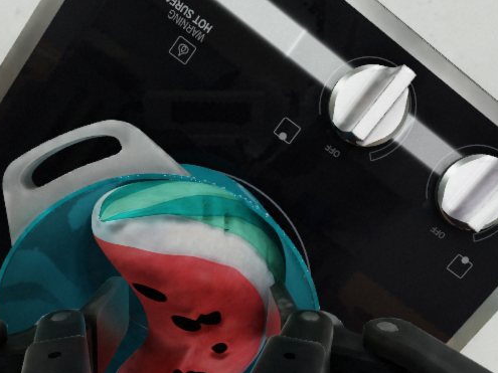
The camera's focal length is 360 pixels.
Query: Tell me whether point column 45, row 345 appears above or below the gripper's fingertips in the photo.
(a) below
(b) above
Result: a
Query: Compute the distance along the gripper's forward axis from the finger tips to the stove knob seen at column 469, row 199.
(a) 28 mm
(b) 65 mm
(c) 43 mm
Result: c
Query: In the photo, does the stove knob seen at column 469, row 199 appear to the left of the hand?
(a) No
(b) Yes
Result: a
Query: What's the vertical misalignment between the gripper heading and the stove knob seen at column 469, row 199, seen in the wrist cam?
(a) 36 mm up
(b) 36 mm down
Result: a
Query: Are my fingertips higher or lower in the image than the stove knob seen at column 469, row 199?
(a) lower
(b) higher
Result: a
